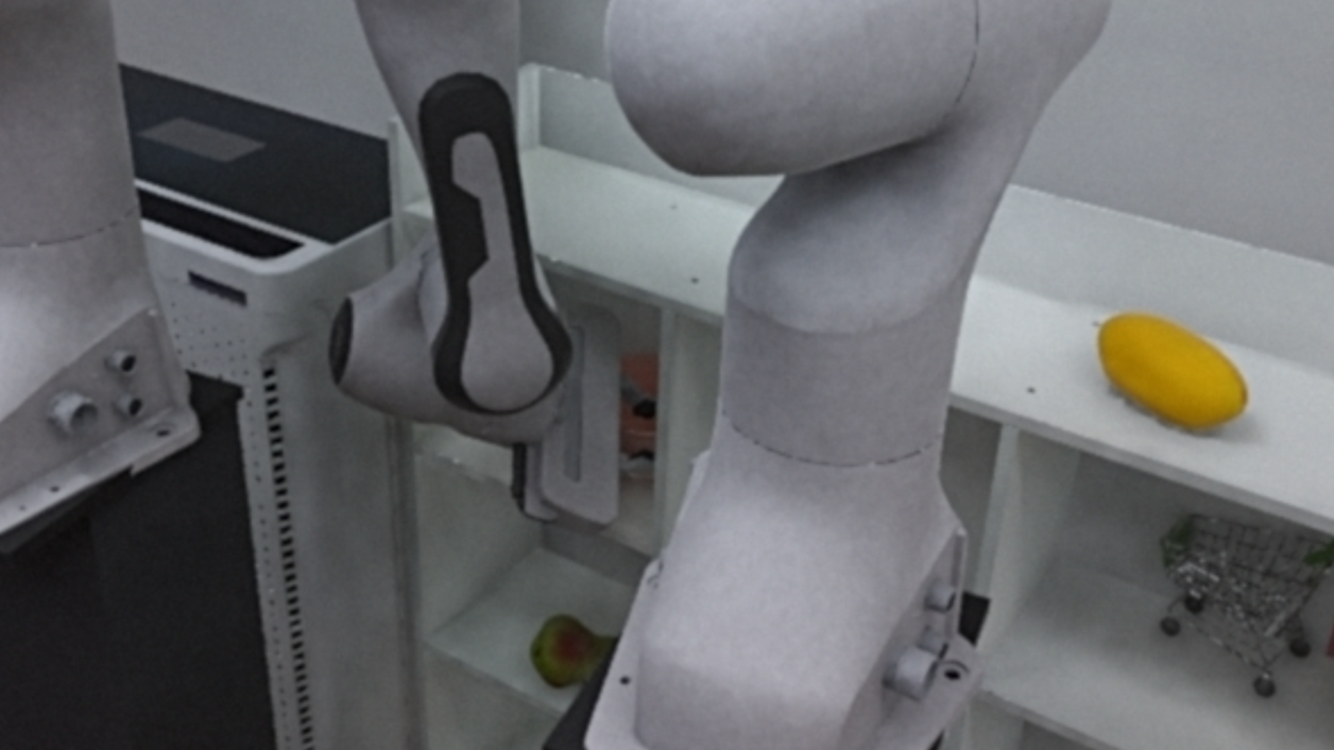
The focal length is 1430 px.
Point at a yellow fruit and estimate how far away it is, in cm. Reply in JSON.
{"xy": [1153, 345], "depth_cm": 95.2}
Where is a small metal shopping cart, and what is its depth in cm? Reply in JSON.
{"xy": [1169, 556], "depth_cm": 110.8}
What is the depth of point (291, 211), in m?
1.253
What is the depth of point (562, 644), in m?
1.374
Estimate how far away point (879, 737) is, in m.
0.678
